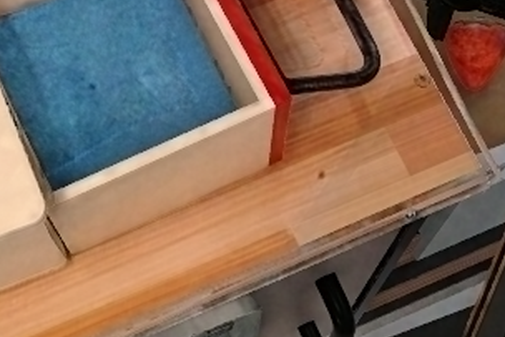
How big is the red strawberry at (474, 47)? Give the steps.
Real size ≈ 3.9 cm
Opposite edges: (453, 69), (499, 23)
Size in the image = sqrt((499 - 453)^2 + (69 - 23)^2) = 65 px
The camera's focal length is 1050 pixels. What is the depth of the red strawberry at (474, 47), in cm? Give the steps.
Distance from the camera = focal length * real size / size in the image = 1050 * 3.9 / 65 = 63.0 cm
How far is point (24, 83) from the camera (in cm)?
50.7
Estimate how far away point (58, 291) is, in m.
0.538
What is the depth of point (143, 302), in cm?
53.5
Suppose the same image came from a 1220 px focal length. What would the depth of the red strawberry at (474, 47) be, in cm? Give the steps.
Distance from the camera = focal length * real size / size in the image = 1220 * 3.9 / 65 = 73.2 cm
